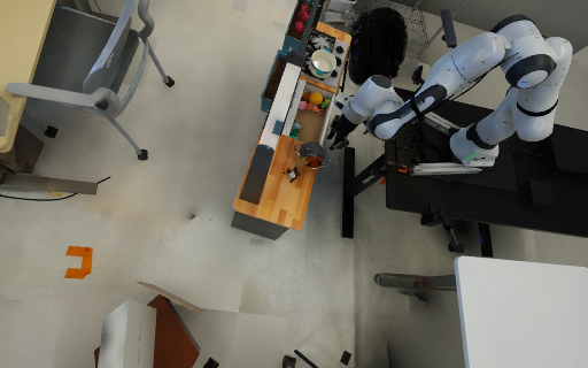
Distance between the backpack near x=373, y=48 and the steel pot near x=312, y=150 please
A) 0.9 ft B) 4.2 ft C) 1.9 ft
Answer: B) 4.2 ft
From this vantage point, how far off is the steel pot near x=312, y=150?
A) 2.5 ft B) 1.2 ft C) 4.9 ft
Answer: C) 4.9 ft
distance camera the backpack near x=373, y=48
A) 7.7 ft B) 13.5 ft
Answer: A) 7.7 ft
